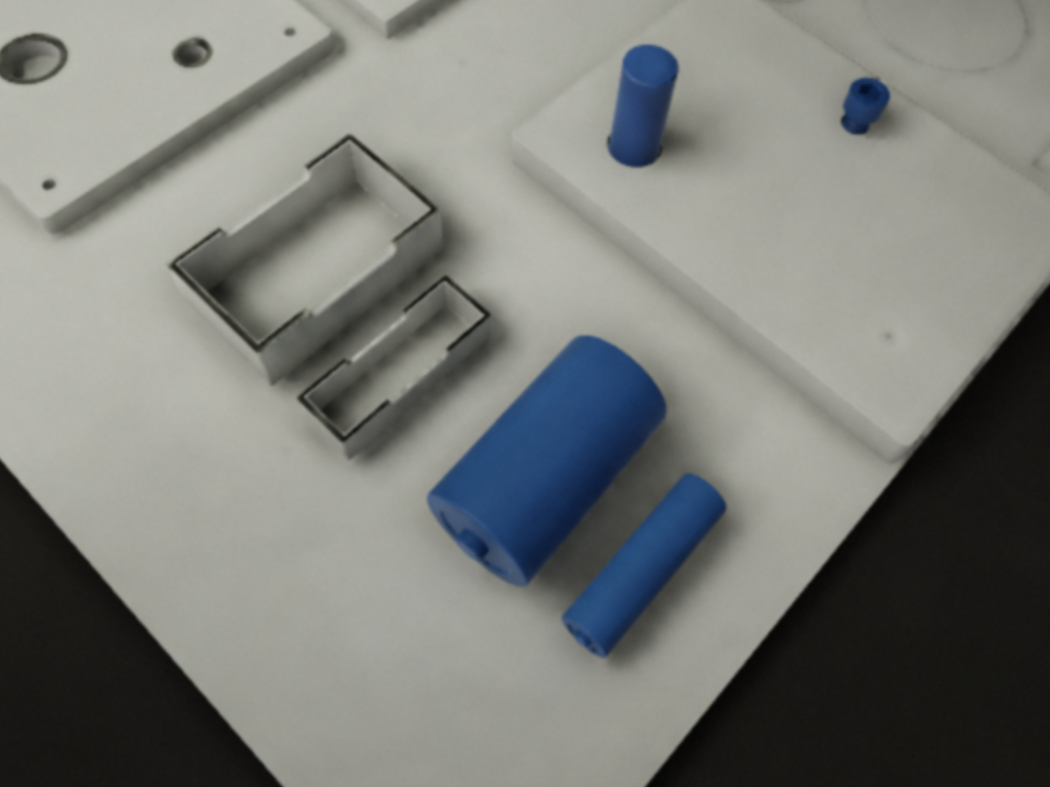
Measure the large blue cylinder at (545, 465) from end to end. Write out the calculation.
Actual size ≈ 6.3 cm
Edges: (464, 553), (639, 365)
Size in the image = √((639 − 464)² + (553 − 365)²) = 257 px
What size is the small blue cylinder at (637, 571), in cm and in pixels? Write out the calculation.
Actual size ≈ 5.2 cm
Edges: (579, 643), (709, 483)
Size in the image = √((709 − 579)² + (643 − 483)²) = 206 px
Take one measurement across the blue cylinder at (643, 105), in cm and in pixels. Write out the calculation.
Actual size ≈ 1.6 cm
Edges: (615, 100), (668, 111)
Size in the image = √((668 − 615)² + (111 − 100)²) = 54 px
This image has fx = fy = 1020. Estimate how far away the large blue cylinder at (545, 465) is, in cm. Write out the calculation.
Distance from the camera = focal length × actual size / size in the image = 1020 × 6.3 / 257 = 25.0 cm
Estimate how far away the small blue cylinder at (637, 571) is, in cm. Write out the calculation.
Distance from the camera = focal length × actual size / size in the image = 1020 × 5.2 / 206 = 25.7 cm
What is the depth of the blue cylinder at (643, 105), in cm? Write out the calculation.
Distance from the camera = focal length × actual size / size in the image = 1020 × 1.6 / 54 = 30.2 cm
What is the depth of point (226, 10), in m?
0.341
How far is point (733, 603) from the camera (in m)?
0.263
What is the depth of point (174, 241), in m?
0.305
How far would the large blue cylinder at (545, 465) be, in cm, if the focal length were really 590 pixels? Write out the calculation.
Distance from the camera = focal length × actual size / size in the image = 590 × 6.3 / 257 = 14.5 cm
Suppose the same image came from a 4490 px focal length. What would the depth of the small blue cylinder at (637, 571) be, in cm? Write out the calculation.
Distance from the camera = focal length × actual size / size in the image = 4490 × 5.2 / 206 = 113.3 cm
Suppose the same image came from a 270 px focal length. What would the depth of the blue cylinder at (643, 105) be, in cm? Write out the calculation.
Distance from the camera = focal length × actual size / size in the image = 270 × 1.6 / 54 = 8.0 cm
